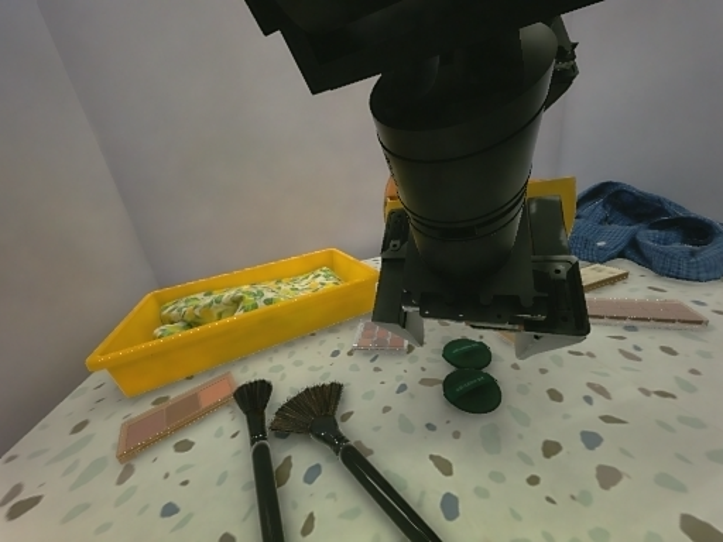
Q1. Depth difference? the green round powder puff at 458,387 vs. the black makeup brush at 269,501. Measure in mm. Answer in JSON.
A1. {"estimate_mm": 72}

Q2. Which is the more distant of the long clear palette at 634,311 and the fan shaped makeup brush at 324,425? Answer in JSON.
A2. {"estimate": "long clear palette"}

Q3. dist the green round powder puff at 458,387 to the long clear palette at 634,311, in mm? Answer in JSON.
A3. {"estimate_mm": 257}

